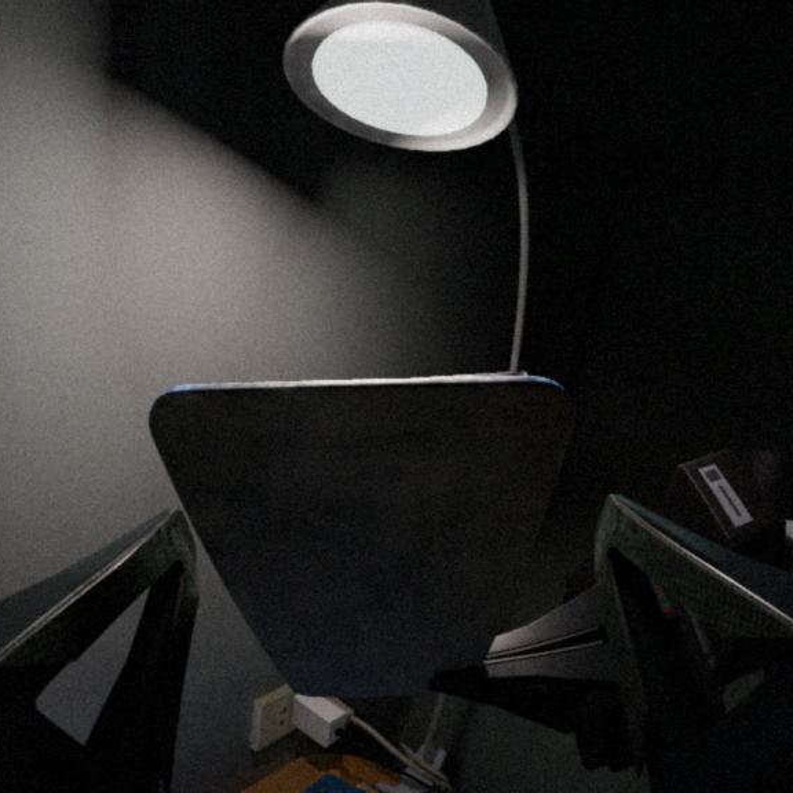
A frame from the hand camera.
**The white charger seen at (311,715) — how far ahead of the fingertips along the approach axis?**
Depth-wise, along the approach, the white charger seen at (311,715) lies in front of the fingers by 8.8 cm.

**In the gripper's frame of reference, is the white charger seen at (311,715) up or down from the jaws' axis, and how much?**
For the arm to point straight at the white charger seen at (311,715), its up/down shift in the end effector's frame is 32.8 cm down.

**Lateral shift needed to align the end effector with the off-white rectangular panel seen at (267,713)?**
The side-to-side move that centers the gripper on the off-white rectangular panel seen at (267,713) is 10.8 cm left.

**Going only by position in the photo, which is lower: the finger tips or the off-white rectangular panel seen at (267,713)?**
In the photo, the off-white rectangular panel seen at (267,713) appears lower than the finger tips.

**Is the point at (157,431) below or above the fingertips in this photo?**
In the photo, the point at (157,431) is above the fingertips.

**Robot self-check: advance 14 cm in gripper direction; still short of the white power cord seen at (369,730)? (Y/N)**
N

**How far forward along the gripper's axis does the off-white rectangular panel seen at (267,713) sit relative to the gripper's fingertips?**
The approach-axis offset between the TCP and the off-white rectangular panel seen at (267,713) is 8.1 cm.

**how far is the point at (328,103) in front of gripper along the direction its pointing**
The point at (328,103) lies ahead of the gripper tips, along the gripper axis, by 13.8 cm.

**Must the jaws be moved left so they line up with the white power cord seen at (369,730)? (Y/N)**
Y

